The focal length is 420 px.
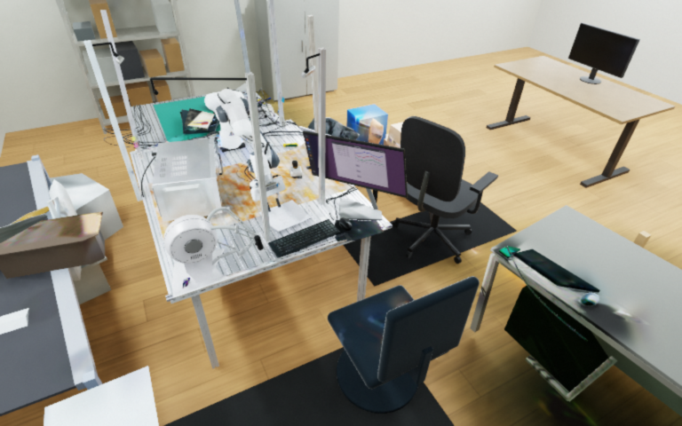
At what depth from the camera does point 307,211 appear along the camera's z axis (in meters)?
2.44

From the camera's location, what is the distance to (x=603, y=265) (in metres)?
2.15

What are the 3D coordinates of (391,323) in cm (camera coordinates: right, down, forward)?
(18.6, 41.1, 155.9)

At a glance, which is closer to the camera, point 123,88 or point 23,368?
point 23,368

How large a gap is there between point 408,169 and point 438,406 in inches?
58.34

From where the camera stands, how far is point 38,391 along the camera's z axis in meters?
1.60

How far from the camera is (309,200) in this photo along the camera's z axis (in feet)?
8.28

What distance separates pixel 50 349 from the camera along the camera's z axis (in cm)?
174.3

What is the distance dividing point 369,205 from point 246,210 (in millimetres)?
724

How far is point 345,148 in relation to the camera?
86.17 inches

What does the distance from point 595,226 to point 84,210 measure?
336.9 centimetres

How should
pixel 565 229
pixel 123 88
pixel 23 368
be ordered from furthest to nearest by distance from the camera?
1. pixel 123 88
2. pixel 565 229
3. pixel 23 368

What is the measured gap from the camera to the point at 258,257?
213.1 cm

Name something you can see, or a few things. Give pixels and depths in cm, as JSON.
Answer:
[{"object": "screen", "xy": [380, 161], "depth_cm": 211.2}, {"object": "black keyboard", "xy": [289, 247], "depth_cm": 217.1}, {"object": "light grey box", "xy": [175, 177], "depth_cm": 219.6}, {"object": "printed paper sheet", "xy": [289, 216], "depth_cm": 239.3}]

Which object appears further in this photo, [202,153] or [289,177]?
[289,177]

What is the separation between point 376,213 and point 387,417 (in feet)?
3.63

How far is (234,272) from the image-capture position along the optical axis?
2.03 meters

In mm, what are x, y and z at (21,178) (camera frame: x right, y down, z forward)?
(-2056, -220, 2701)
